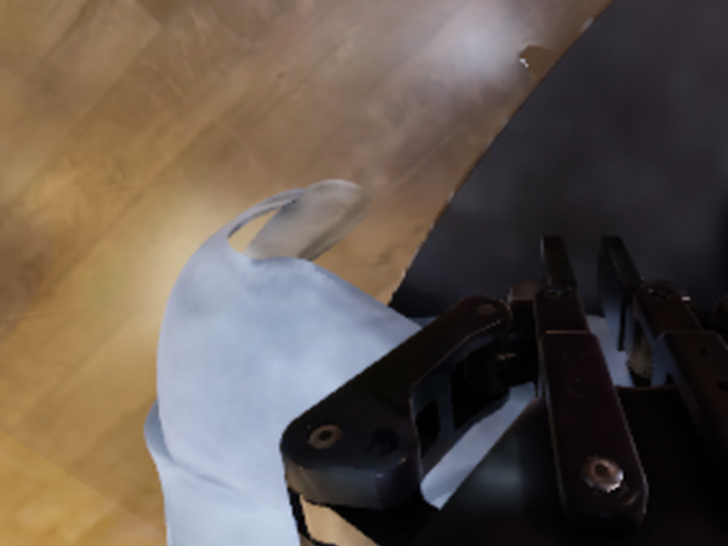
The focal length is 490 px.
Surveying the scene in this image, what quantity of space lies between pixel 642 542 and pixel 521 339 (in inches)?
2.18

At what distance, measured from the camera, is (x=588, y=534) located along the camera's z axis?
65 mm

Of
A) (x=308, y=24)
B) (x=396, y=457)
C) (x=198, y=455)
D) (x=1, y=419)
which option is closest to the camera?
(x=396, y=457)

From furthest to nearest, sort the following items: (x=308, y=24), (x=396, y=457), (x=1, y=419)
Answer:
(x=1, y=419)
(x=308, y=24)
(x=396, y=457)

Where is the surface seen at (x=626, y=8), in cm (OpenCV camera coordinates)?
(8.7, -8.7, 13.5)

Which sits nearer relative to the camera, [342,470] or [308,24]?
[342,470]

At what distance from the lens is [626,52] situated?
141 mm

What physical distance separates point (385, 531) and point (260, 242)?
22.9cm

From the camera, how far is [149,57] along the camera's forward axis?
96.4 centimetres

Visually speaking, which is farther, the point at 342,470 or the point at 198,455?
the point at 198,455

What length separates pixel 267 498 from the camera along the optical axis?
22.6 cm

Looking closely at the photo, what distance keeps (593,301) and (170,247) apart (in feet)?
3.444

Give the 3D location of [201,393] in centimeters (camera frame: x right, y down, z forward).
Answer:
(-5.5, 4.5, 23.1)

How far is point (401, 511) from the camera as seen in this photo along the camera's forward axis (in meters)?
0.085

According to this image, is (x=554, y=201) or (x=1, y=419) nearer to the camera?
(x=554, y=201)

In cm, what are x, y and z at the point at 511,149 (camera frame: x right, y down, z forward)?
(5.6, -4.5, 16.7)

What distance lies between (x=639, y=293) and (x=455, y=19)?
2.653 ft

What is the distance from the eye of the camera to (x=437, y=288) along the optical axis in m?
0.201

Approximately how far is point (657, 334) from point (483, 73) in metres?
0.817

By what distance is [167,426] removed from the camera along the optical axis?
25.4cm

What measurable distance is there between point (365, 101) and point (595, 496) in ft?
2.941

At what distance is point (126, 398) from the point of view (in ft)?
4.447

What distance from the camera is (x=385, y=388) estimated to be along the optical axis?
98mm
